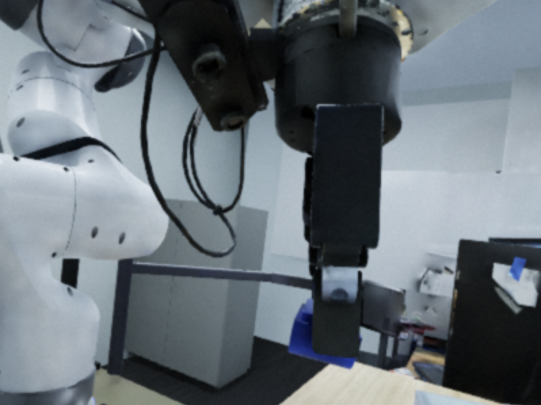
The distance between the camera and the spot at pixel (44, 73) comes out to 49.0 cm.
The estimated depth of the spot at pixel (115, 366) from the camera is 75.5 cm.
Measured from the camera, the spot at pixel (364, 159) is 14.0 cm away.
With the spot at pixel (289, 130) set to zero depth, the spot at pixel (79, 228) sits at 16.5 cm.
